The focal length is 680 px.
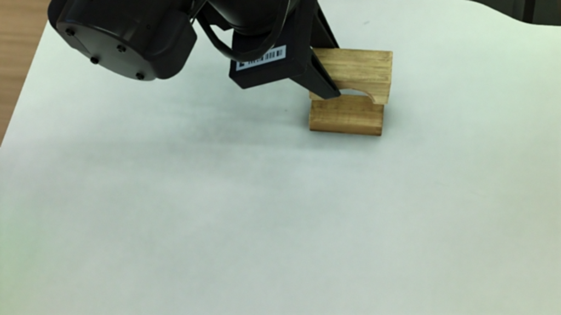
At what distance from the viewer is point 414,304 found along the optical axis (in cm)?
48.7

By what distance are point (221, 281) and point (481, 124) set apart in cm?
24.6

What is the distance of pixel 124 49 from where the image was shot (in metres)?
0.34

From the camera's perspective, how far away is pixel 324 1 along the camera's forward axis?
62.7cm

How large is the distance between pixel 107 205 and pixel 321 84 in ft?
0.66

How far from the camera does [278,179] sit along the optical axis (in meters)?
0.54

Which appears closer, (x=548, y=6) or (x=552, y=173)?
(x=552, y=173)

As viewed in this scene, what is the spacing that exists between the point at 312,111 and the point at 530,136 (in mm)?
177

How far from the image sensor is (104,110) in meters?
0.58

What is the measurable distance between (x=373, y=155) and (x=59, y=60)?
297 mm

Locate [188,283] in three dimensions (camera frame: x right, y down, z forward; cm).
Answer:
(-6.9, 9.4, 50.6)

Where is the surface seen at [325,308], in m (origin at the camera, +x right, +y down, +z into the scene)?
(0.033, 0.110, 0.490)

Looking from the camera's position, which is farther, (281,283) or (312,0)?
(281,283)

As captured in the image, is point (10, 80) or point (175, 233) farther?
point (10, 80)

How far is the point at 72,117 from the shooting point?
584 mm

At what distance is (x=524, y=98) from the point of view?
563 millimetres

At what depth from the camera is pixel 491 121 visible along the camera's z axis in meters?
0.56
